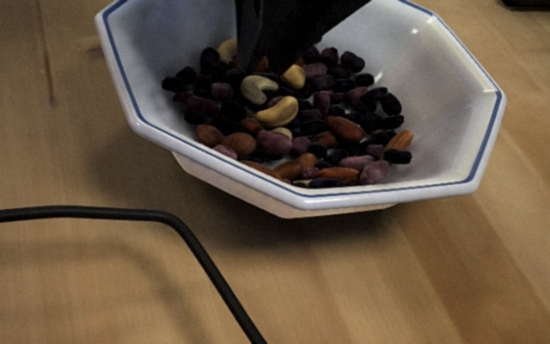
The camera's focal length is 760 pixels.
the surface at x=381, y=310 depth (from camera) (inches):
11.4
depth to the surface at x=463, y=125 (inches):
12.5
the surface at x=530, y=221 depth estimate (inches):
13.6
real distance the cashew at x=256, y=96 to the almond at x=345, y=132 (inches):
1.7
